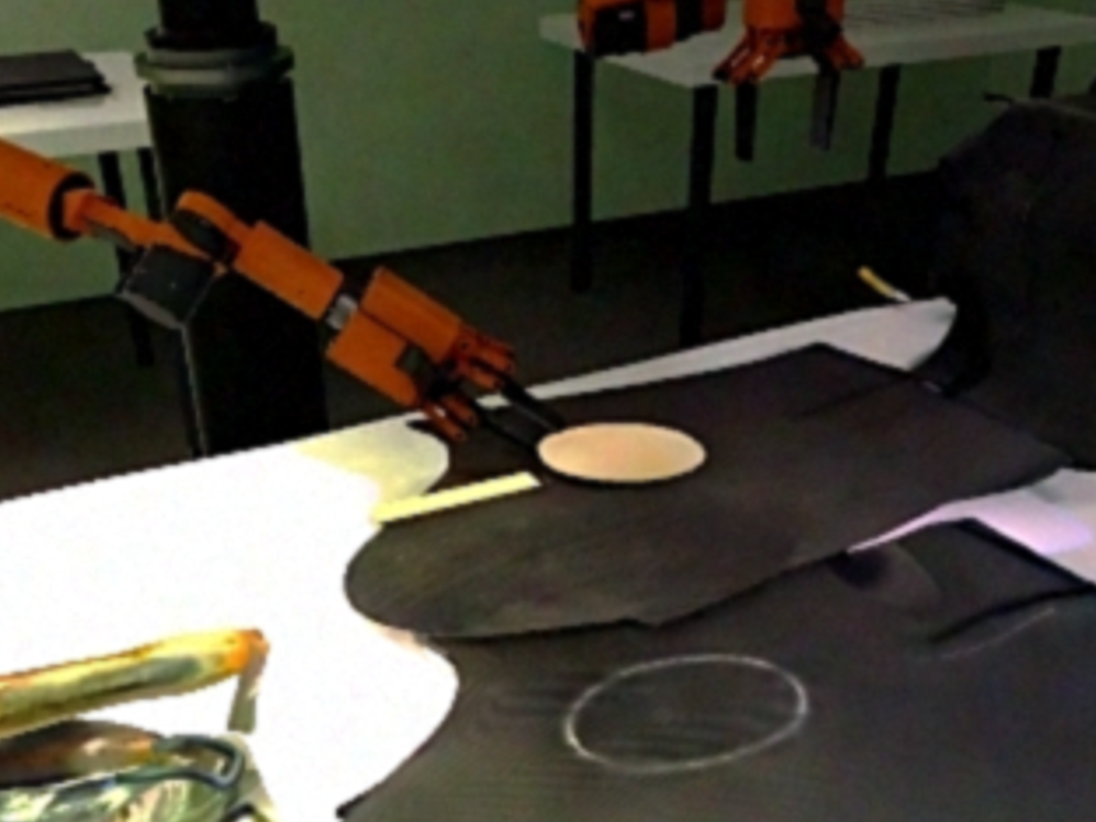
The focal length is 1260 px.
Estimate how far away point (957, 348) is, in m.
1.31
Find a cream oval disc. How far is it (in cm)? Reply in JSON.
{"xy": [579, 459], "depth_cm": 109.5}
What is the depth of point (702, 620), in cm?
90.6
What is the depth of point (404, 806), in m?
0.74
